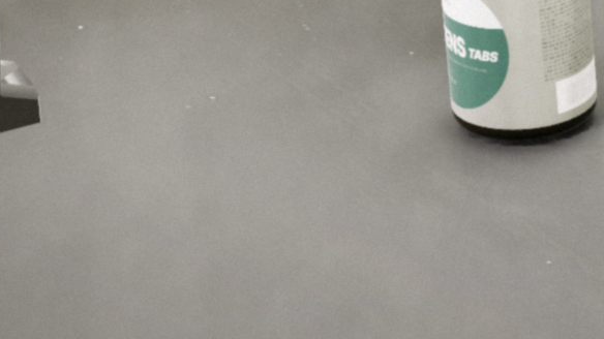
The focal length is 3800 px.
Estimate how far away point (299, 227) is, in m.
1.58
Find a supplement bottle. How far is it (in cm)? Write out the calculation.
Pixel: (545, 51)
Opposite edges: (444, 31), (591, 20)
Apparent size = √((591 - 444)² + (31 - 20)²) = 147 px
Actual size ≈ 6.3 cm
Depth = focal length × actual size / apparent size = 3800 × 6.3 / 147 = 162.9 cm
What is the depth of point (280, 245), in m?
1.56
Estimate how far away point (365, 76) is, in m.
1.72
